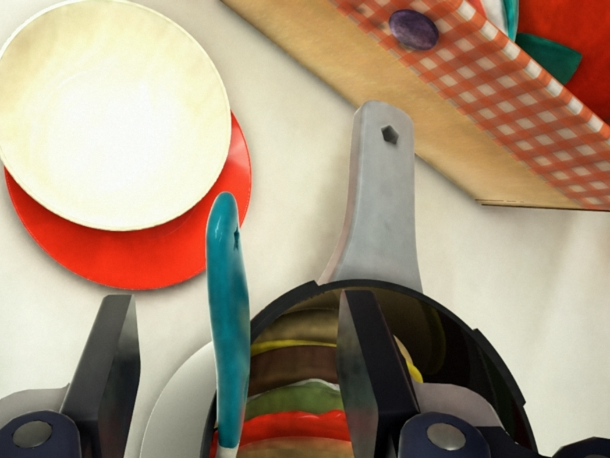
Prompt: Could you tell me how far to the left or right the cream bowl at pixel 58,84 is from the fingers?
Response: Left by 6.8 cm

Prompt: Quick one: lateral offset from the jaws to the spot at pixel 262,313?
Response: Right by 0.7 cm

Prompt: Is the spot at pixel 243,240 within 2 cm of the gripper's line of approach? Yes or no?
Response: No

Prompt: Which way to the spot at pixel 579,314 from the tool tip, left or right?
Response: Right

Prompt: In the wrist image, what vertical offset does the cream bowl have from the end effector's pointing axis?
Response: Up by 2.6 cm

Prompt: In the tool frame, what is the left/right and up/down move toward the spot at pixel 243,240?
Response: Right by 0.2 cm and down by 4.1 cm

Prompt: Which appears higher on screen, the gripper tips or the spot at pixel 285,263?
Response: The spot at pixel 285,263

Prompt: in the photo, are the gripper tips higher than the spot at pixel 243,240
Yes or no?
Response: No

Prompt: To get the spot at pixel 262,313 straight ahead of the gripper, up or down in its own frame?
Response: Down

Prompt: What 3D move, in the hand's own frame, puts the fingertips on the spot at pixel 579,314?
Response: Right by 18.5 cm, down by 10.8 cm and forward by 17.3 cm

